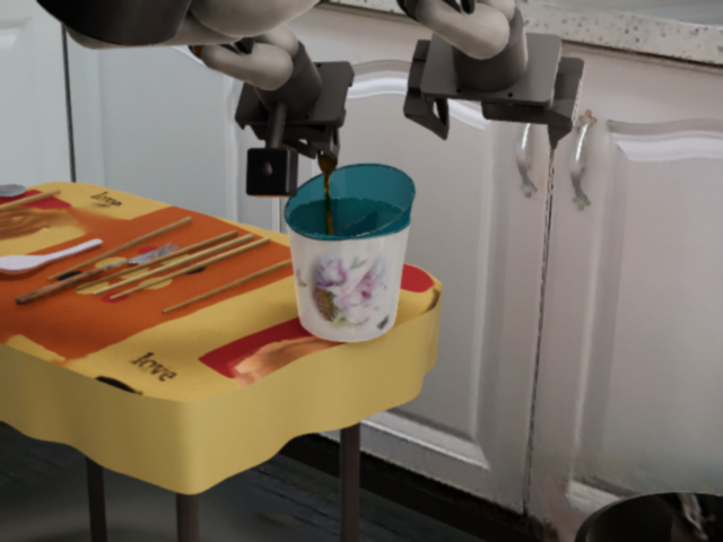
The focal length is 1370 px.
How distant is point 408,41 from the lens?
171.9 centimetres

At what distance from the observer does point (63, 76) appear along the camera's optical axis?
2156 millimetres

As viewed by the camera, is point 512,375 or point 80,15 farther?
point 512,375

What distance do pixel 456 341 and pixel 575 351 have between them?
182 millimetres

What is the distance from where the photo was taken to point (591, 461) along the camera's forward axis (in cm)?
171.8

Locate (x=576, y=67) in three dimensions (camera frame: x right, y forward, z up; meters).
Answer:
(0.170, 1.082, 0.162)

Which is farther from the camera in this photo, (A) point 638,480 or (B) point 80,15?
(A) point 638,480

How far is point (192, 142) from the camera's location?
2.02m

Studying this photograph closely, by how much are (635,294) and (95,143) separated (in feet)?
3.14

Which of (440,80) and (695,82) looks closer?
(440,80)

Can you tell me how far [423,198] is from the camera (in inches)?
69.85

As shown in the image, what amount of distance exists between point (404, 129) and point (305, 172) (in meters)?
0.19

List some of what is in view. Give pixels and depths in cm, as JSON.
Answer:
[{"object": "wooden chopstick", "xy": [170, 265], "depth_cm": 146.8}, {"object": "white floral container", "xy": [330, 305], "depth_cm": 127.9}]

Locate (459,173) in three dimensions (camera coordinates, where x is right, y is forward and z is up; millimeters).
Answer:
(123, 1725, 123)

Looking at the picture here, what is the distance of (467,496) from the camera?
1870mm

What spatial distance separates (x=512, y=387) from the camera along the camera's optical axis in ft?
5.80

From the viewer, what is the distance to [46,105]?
2.15 metres

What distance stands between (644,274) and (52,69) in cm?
102.9
